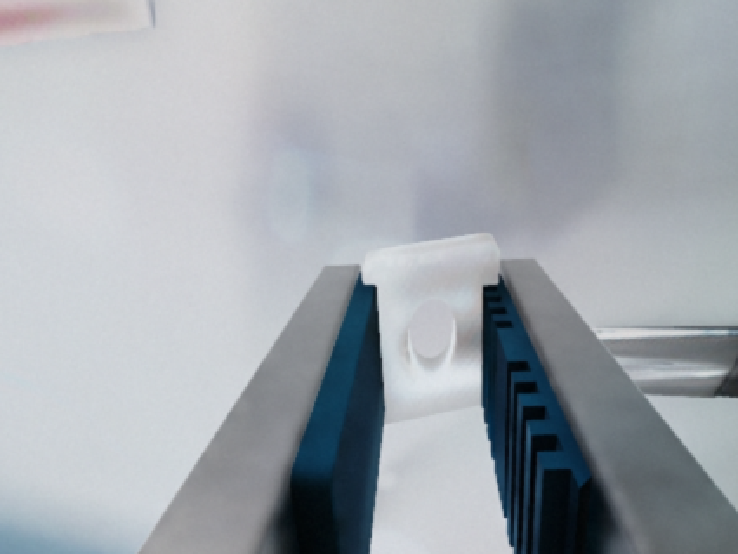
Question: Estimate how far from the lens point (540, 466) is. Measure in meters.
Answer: 0.036

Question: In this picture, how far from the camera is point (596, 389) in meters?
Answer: 0.042

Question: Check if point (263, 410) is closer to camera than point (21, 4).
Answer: Yep

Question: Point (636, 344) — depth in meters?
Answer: 0.129

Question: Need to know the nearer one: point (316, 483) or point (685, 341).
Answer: point (316, 483)

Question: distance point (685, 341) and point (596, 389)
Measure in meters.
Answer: 0.106

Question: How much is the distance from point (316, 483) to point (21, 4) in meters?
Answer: 0.137

